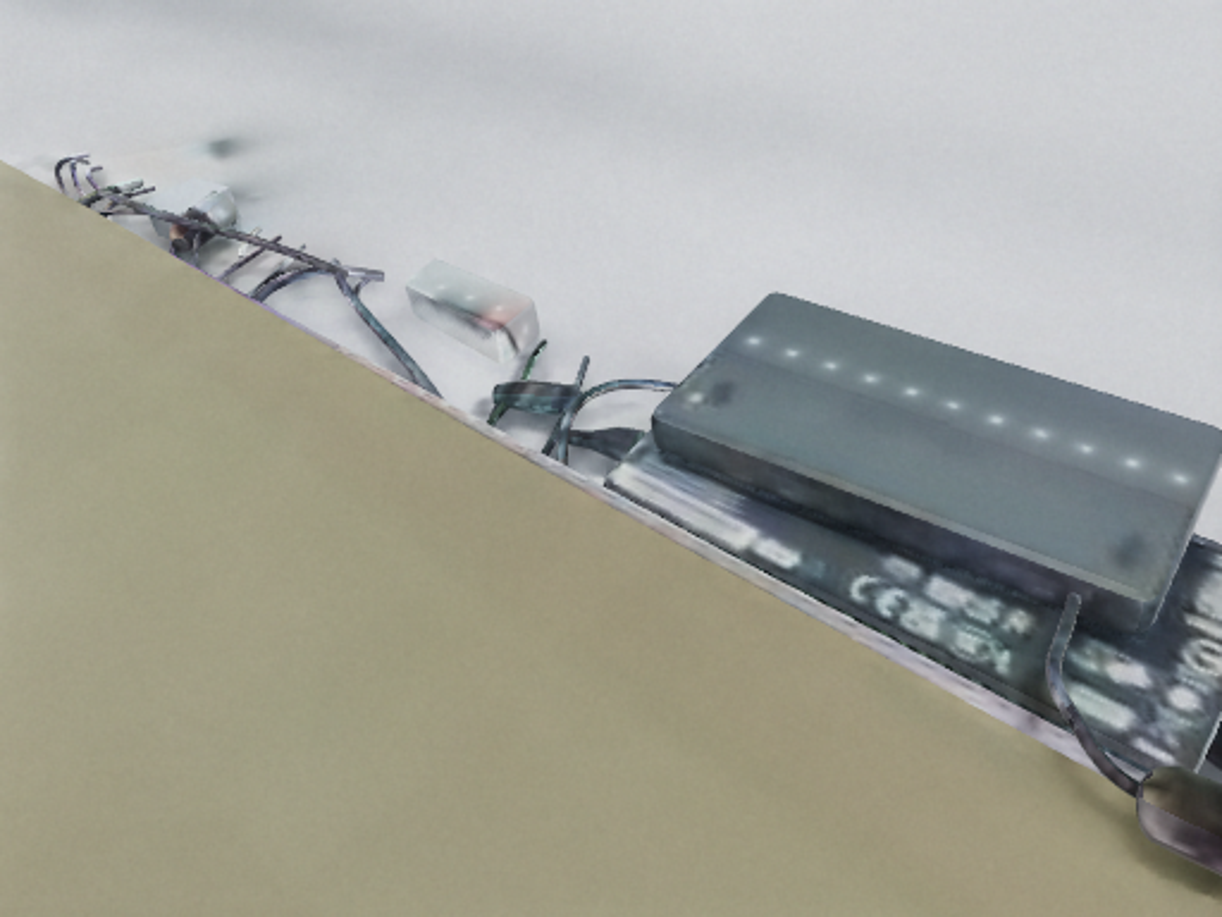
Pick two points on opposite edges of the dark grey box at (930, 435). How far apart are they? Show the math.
True size ≈ 16.1 cm
Edge pixels: (713, 349), (1190, 538)
Size in the image = √((1190 - 713)² + (538 - 349)²) = 513 px
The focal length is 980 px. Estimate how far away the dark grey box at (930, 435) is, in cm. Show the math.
Depth = focal length × true size / size in the image = 980 × 16.1 / 513 = 30.8 cm
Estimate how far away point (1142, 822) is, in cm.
19.8
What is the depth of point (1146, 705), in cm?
24.6
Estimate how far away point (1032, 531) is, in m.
0.274
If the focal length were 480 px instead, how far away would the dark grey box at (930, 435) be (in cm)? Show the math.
Depth = focal length × true size / size in the image = 480 × 16.1 / 513 = 15.1 cm
